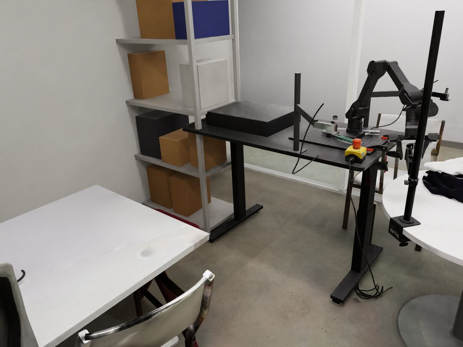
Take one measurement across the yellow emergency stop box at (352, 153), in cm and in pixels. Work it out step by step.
Actual span ≈ 10.1 cm
Edges: (344, 153), (365, 155)
Span in the image = √((365 − 344)² + (155 − 153)²) = 21 px
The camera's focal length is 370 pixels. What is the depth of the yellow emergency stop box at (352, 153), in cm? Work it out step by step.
Depth = focal length × actual span ÷ span in the image = 370 × 10.1 ÷ 21 = 178.0 cm
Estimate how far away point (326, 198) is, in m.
3.163
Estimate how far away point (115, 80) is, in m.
2.609
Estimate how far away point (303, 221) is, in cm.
284.5
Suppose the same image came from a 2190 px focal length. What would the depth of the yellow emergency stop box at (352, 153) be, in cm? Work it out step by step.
Depth = focal length × actual span ÷ span in the image = 2190 × 10.1 ÷ 21 = 1053.3 cm
